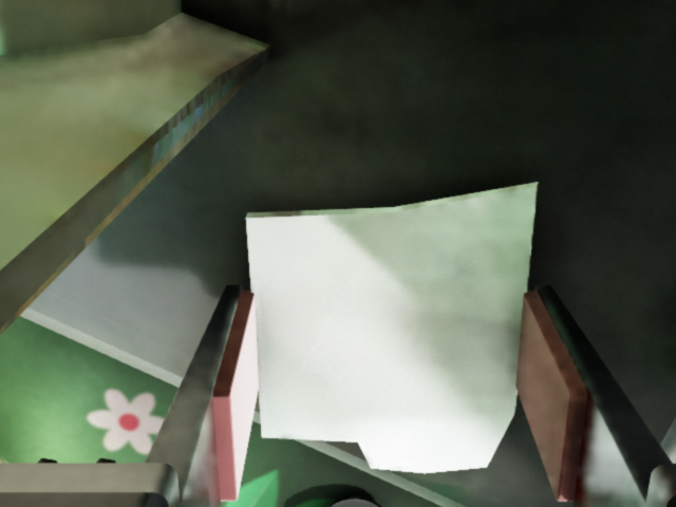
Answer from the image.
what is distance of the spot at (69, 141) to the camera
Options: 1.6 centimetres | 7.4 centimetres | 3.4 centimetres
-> 7.4 centimetres
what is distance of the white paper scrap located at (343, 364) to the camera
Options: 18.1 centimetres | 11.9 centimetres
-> 18.1 centimetres
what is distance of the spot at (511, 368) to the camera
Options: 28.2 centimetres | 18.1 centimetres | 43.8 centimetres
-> 18.1 centimetres
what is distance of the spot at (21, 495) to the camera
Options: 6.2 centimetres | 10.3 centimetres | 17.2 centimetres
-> 10.3 centimetres
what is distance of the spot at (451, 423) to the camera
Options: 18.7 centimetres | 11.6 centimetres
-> 18.7 centimetres
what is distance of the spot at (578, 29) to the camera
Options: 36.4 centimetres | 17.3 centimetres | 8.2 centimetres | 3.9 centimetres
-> 17.3 centimetres
